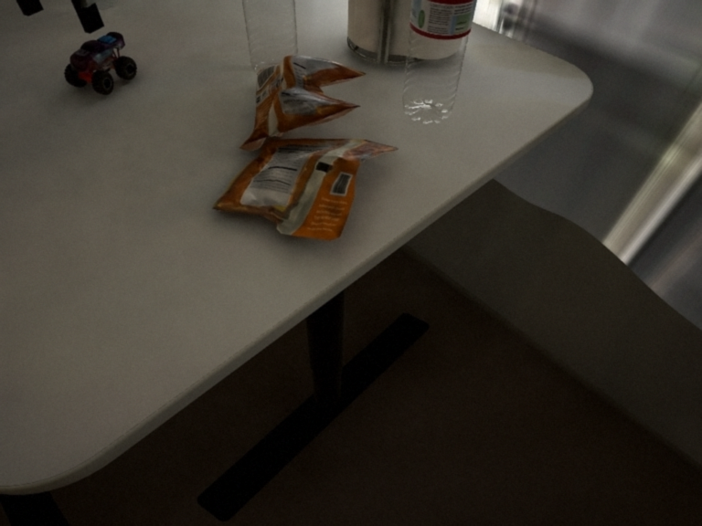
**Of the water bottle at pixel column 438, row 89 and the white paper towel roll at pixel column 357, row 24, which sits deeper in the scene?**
The white paper towel roll

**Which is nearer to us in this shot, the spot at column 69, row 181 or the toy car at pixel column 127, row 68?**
The spot at column 69, row 181

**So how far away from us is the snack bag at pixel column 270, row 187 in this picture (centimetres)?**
41.6 cm

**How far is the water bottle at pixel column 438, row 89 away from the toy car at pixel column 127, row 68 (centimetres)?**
38.9 cm

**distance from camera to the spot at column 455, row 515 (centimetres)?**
93.3 cm

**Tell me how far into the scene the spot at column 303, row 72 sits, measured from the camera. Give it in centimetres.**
48.1 cm

